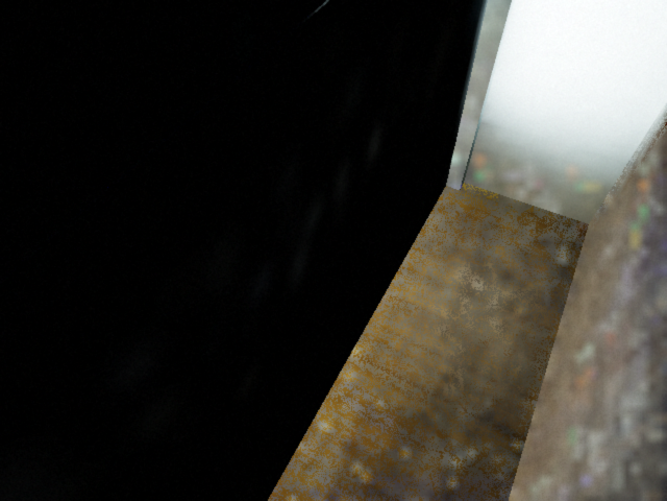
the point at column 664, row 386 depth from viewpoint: 82 cm.
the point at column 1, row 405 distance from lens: 47 cm.
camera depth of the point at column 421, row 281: 215 cm.
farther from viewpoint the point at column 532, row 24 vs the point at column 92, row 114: The point at column 532, row 24.
